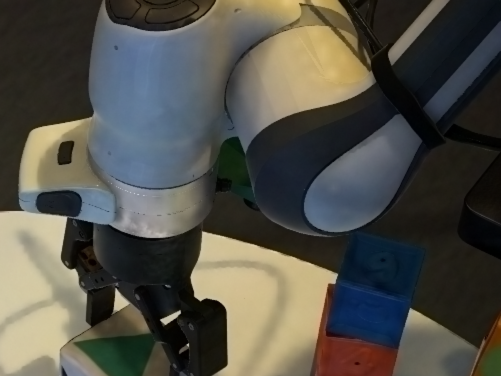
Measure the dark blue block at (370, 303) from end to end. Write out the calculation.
True size: about 7.5 cm
Edge pixels: (361, 339), (388, 239)
Apparent size = sqrt((388 - 361)^2 + (339 - 239)^2) = 104 px
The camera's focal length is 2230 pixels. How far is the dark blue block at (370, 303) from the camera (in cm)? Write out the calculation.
Distance from the camera = focal length * true size / apparent size = 2230 * 7.5 / 104 = 160.8 cm
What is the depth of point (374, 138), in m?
1.336
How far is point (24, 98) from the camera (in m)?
2.997
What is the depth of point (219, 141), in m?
1.448
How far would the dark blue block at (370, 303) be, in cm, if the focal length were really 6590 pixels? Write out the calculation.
Distance from the camera = focal length * true size / apparent size = 6590 * 7.5 / 104 = 475.2 cm
